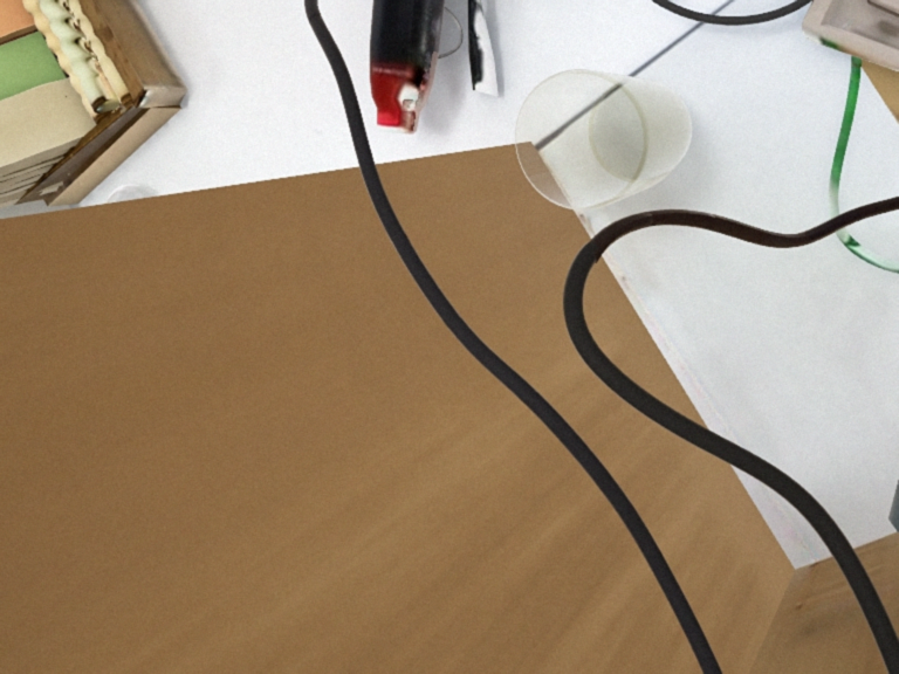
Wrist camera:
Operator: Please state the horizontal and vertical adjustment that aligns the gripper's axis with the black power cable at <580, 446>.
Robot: 1.9 in right; 5.3 in down
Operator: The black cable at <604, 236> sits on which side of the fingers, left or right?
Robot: Right
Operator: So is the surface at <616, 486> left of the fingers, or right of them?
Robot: Right
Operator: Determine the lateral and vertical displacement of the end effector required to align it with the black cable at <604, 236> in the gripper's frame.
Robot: 2.3 in right; 2.7 in down
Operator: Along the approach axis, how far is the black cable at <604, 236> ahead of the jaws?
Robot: About 10.0 in
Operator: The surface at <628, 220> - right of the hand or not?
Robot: Yep
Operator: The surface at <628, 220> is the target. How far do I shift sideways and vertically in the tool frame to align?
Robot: 2.7 in right; 2.6 in down
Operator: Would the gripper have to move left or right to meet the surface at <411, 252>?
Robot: Left
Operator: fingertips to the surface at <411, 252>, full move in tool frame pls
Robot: 0.4 in left; 3.3 in down; 11.0 in forward
